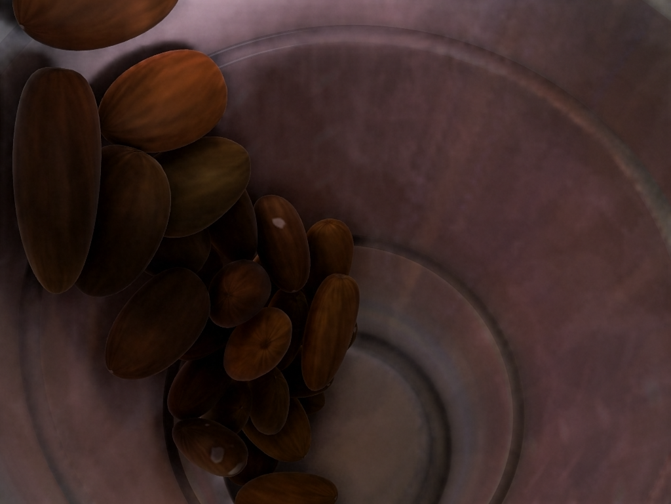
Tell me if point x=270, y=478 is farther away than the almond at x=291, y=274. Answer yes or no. Yes
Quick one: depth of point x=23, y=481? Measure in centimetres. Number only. 6.1
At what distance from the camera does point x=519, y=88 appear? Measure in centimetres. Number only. 10.1
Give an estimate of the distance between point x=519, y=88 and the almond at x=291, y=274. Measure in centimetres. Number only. 4.9
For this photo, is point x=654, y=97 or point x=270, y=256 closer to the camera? point x=654, y=97
